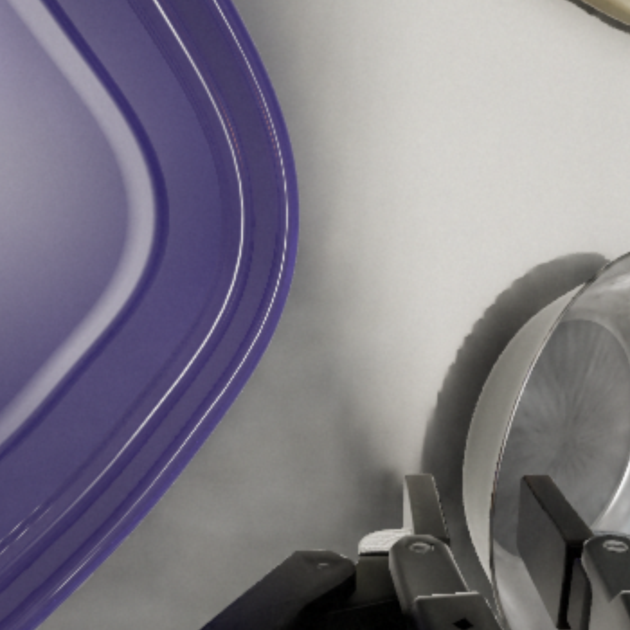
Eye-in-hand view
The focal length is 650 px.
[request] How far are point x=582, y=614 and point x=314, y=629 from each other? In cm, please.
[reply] 5.3 centimetres
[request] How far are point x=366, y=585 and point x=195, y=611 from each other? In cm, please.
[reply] 5.1 centimetres
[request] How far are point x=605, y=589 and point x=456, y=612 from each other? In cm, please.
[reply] 3.1 centimetres
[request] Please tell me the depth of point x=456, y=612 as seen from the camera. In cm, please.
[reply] 9.0 centimetres
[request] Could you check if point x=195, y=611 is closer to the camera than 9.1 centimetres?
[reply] nope
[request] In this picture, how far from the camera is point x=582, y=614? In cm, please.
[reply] 11.7 centimetres
